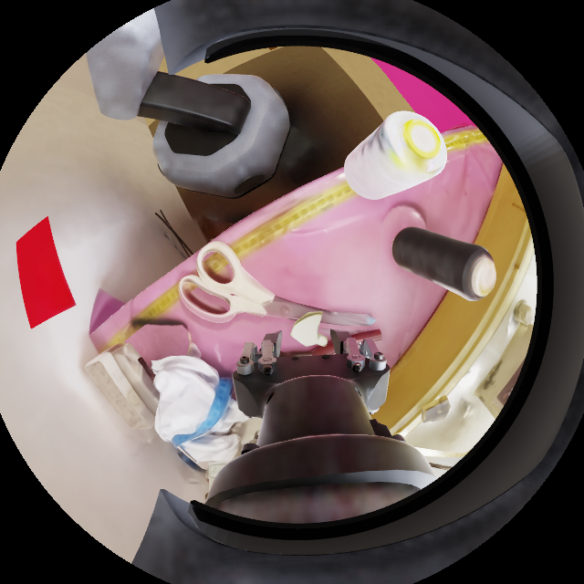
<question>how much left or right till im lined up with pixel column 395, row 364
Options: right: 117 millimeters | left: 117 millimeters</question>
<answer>right: 117 millimeters</answer>
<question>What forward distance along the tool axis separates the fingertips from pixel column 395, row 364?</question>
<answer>12 millimeters</answer>
